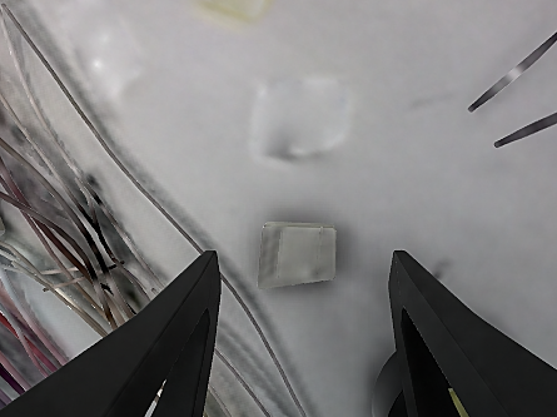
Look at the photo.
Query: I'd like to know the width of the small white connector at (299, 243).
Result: About 25 mm.
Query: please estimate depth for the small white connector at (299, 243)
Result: About 138 mm.
